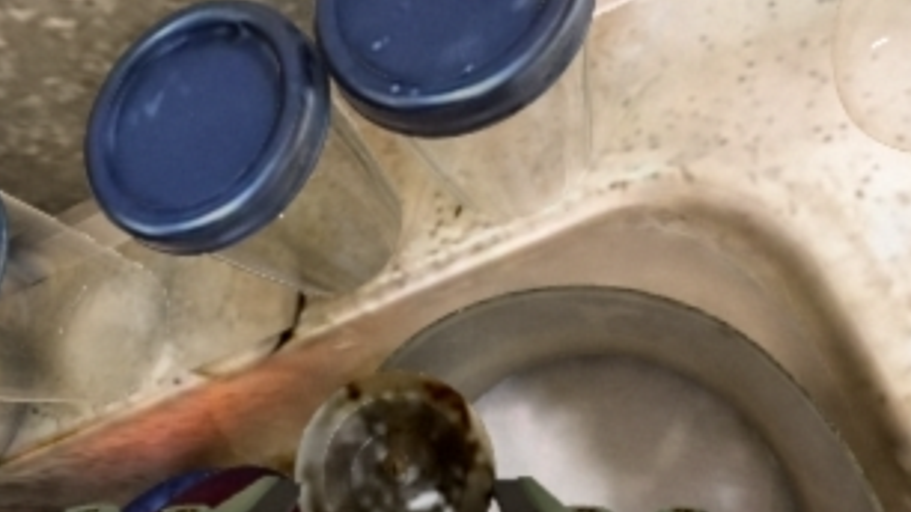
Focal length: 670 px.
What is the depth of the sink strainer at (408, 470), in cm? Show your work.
Actual size ≈ 5.6 cm
Edges: (294, 470), (496, 470)
Size in the image = 496 − 294 = 202 px
Distance = focal length × actual size / size in the image = 670 × 5.6 / 202 = 18.6 cm
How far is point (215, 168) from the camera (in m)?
0.202
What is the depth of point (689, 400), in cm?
31.0
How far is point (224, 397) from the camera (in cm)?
32.6
